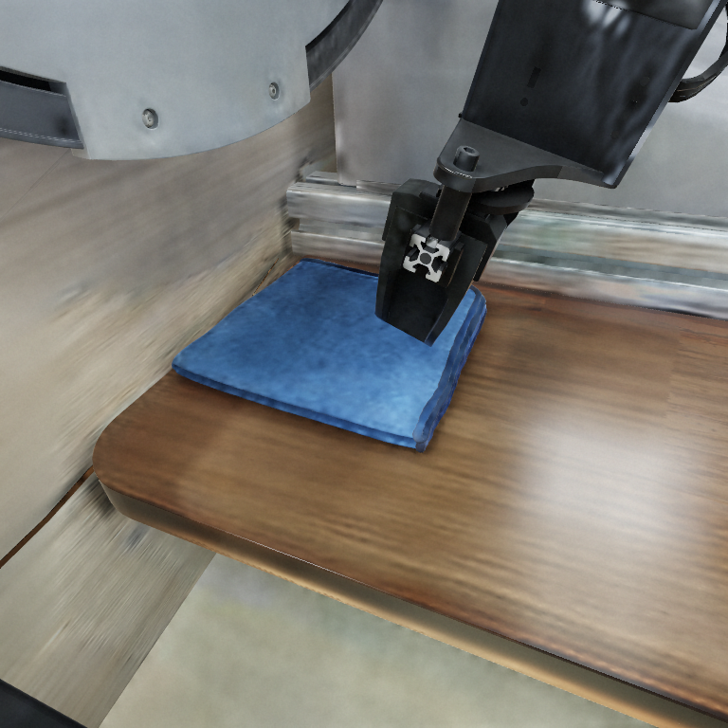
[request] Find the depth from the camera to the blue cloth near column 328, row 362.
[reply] roughly 184 millimetres
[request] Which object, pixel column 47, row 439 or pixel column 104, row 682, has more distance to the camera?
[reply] pixel column 104, row 682
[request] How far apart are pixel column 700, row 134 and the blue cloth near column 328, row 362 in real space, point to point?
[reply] roughly 167 millimetres
